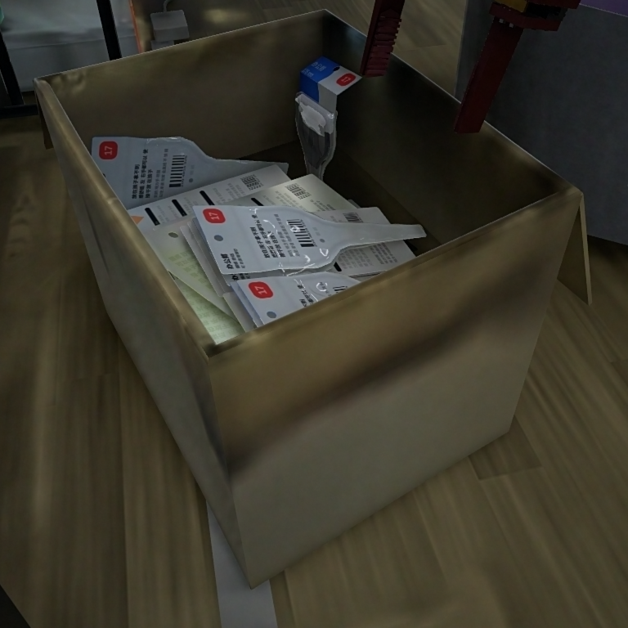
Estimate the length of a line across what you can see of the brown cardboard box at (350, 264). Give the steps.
Physical size ≈ 47.0 cm
Endpoints: (229, 31), (454, 463)
Size in pixels = √((454 − 229)² + (463 − 31)²) = 487 px
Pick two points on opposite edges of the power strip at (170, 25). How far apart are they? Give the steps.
Physical size ≈ 6.6 cm
Endpoints: (153, 28), (187, 23)
Size in pixels = √((187 − 153)² + (28 − 23)²) = 34 px
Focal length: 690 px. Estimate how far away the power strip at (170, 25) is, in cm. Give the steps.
Distance from the camera = focal length × physical size / size in pixels = 690 × 6.6 / 34 = 133.9 cm
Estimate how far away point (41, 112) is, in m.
0.655
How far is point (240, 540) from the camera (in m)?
0.516
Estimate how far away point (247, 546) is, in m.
0.522
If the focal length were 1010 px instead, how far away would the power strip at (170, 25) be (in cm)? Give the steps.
Distance from the camera = focal length × physical size / size in pixels = 1010 × 6.6 / 34 = 196.1 cm
